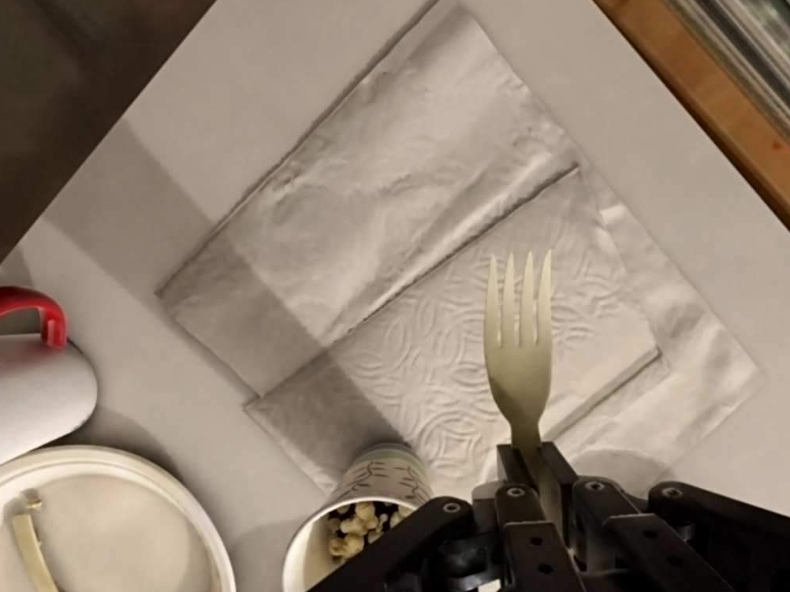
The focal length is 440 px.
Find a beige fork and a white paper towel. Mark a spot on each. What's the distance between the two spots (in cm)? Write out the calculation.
Beige fork: at (531, 381), depth: about 16.1 cm
White paper towel: at (487, 150), depth: about 29.3 cm
Difference in the image plane: about 15.0 cm
Depth difference = 29.3 - 16.1 = 13.2 cm
Straight-line distance = sqrt(difference in the image plane^2 + depth difference^2) = sqrt(15.0^2 + 13.2^2) = 20.0 cm
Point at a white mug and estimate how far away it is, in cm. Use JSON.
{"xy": [39, 399], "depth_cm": 26.3}
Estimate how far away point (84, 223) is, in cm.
29.7
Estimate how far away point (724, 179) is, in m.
0.300
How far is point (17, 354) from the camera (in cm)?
26.2
